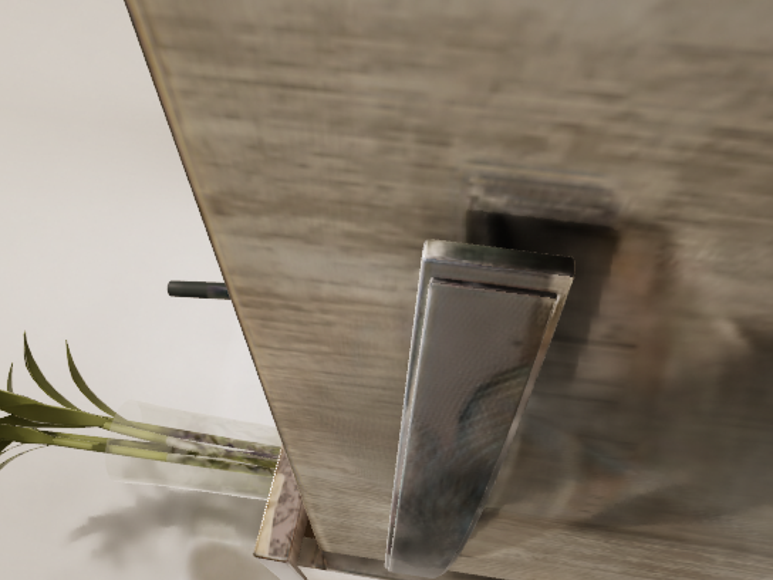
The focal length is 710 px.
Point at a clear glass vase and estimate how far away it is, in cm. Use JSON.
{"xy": [235, 469], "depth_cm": 64.5}
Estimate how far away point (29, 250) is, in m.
0.919
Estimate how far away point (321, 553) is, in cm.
36.6
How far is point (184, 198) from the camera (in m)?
0.948
